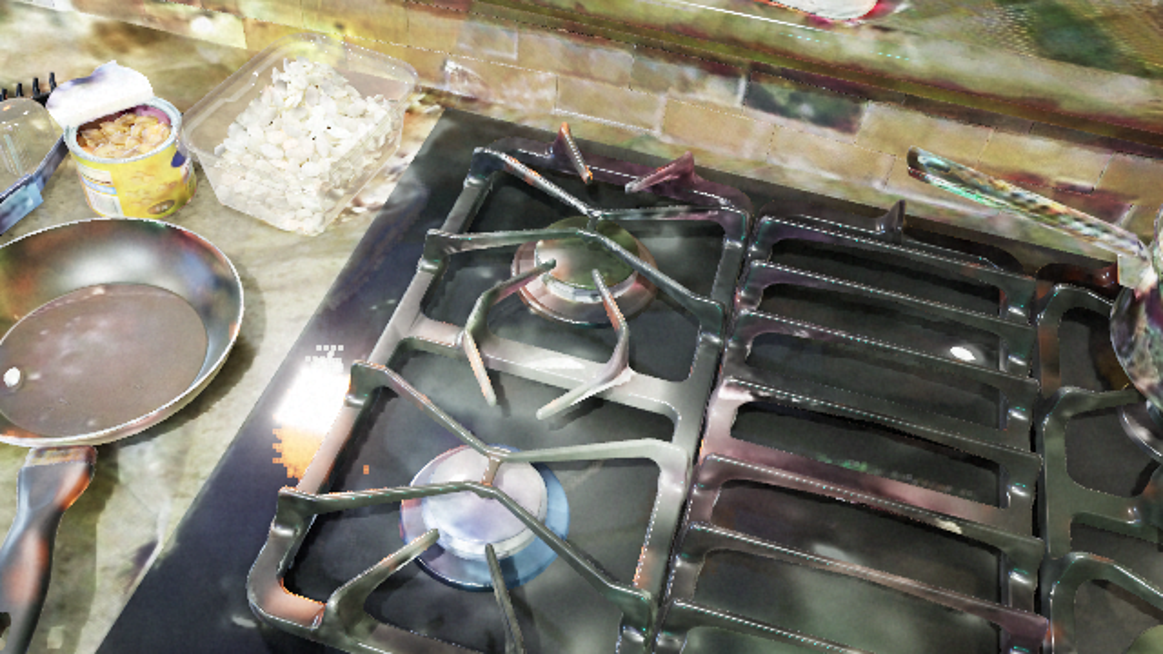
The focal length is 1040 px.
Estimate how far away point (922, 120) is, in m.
0.853
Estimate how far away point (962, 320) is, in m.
0.727
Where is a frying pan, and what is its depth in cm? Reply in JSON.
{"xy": [169, 307], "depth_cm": 74.6}
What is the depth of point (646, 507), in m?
0.663
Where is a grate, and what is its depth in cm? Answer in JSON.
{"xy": [273, 602], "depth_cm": 57.2}
